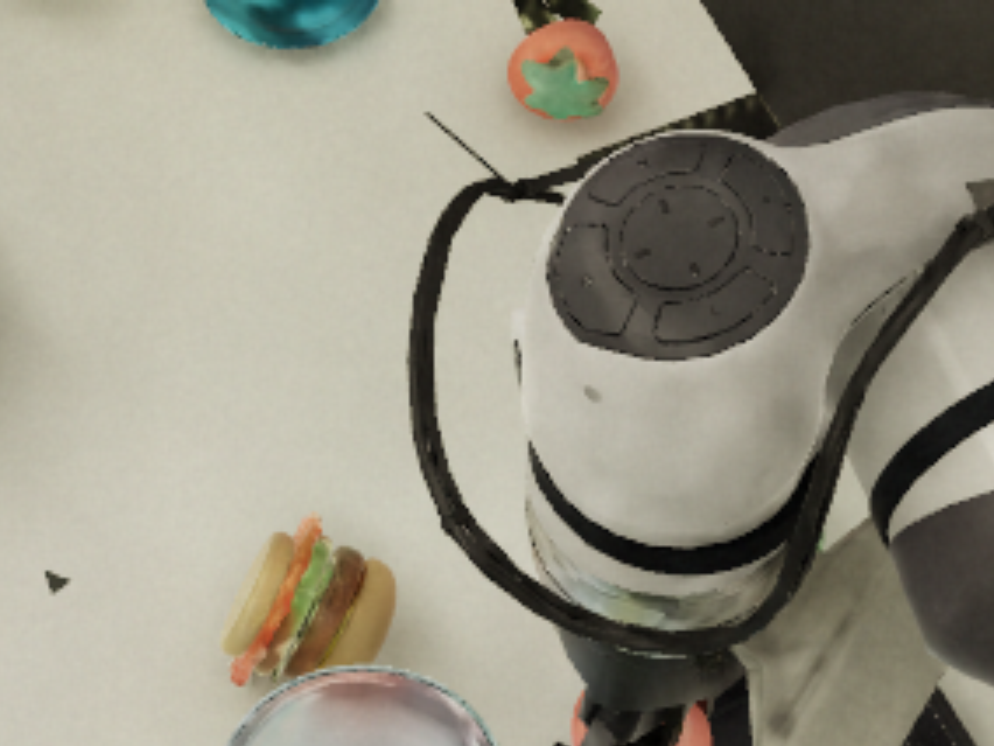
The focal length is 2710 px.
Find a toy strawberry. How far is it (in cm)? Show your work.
Pixel: (554, 82)
Edges: (507, 70), (618, 70)
Span in pixels = 618 − 507 = 111 px
Real span ≈ 5.9 cm
Distance from the camera = focal length × real span ÷ span in pixels = 2710 × 5.9 ÷ 111 = 144.0 cm
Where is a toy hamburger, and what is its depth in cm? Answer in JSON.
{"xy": [292, 600], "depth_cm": 120.0}
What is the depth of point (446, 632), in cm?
127.8
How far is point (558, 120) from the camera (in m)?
1.414
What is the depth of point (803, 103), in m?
2.364
